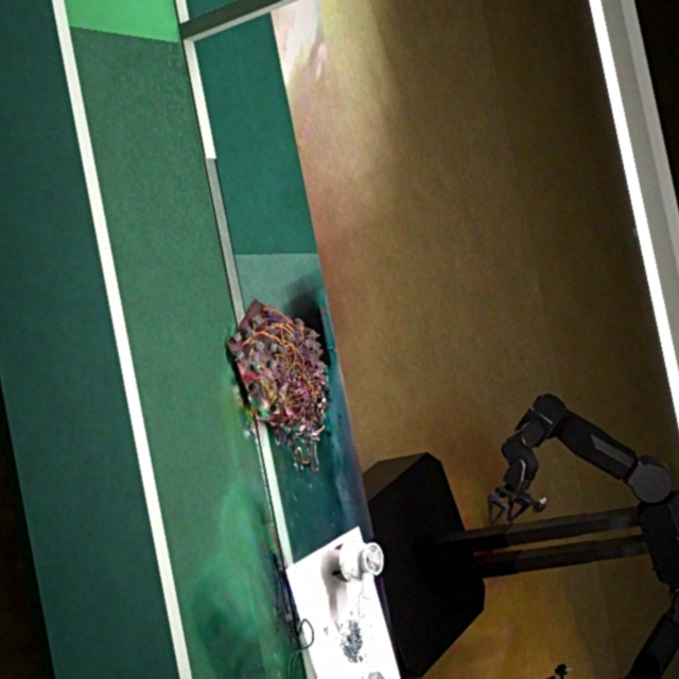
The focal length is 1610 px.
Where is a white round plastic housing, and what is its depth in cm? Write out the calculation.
Pixel: (367, 564)
Opposite edges: (371, 543), (371, 600)
Apparent size = 600 - 543 = 57 px
Real size ≈ 14.5 cm
Depth = focal length × real size / apparent size = 1610 × 14.5 / 57 = 409.6 cm
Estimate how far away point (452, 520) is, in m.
5.584
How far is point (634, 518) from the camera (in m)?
4.912
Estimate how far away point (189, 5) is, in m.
4.109
